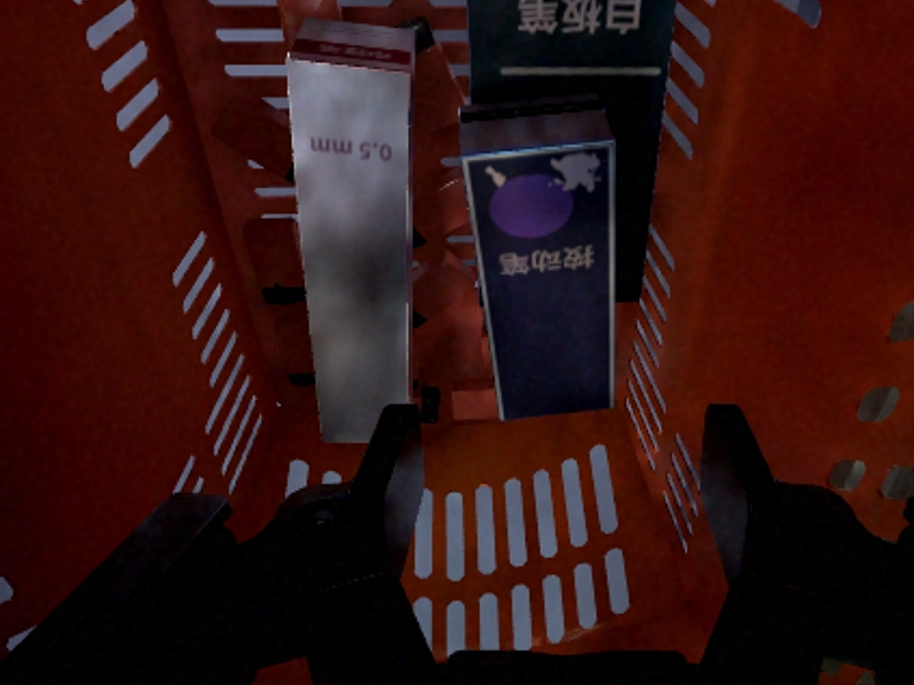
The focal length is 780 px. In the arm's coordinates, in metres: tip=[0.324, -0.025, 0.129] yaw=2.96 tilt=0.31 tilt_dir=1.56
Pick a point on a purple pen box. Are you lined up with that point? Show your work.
Purple pen box: pixel (552, 284)
Spot straight below the gripper: (538, 161)
Error right in the image ~ 0.006 m
Error up in the image ~ -0.053 m
Image right, in the arm's axes = (cos(yaw), sin(yaw)) = (cos(2.96), sin(2.96)) = (-0.984, 0.181)
Image up, in the arm's axes = (-sin(yaw), cos(yaw)) = (-0.181, -0.984)
Move = error right * image right + error up * image up = 0.006 * (-0.984, 0.181) + (-0.053) * (-0.181, -0.984) = (0.004, 0.053) m
Goal = tip + move = (0.324, -0.025) + (0.004, 0.053) = (0.328, 0.028) m
Length of the move = sqrt(0.004**2 + 0.053**2) = 0.053 m
Lined up (within 0.02 m)? 0.053 >= 0.02, so no
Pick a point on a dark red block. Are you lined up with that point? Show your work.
Dark red block: pixel (260, 119)
Spot straight below the gripper: (538, 161)
Error right in the image ~ -0.110 m
Error up in the image ~ -0.014 m (measured in the arm's xy plane; from this camera angle, the point appears above the landing spot)
Image right, in the arm's axes = (cos(yaw), sin(yaw)) = (cos(2.96), sin(2.96)) = (-0.984, 0.181)
Image up, in the arm's axes = (-sin(yaw), cos(yaw)) = (-0.181, -0.984)
Move = error right * image right + error up * image up = -0.110 * (-0.984, 0.181) + (-0.014) * (-0.181, -0.984) = (0.111, -0.006) m
Goal = tip + move = (0.324, -0.025) + (0.111, -0.006) = (0.435, -0.031) m
Length of the move = sqrt(0.111**2 + (-0.006)**2) = 0.111 m
Lined up (within 0.02 m)? 0.111 >= 0.02, so no
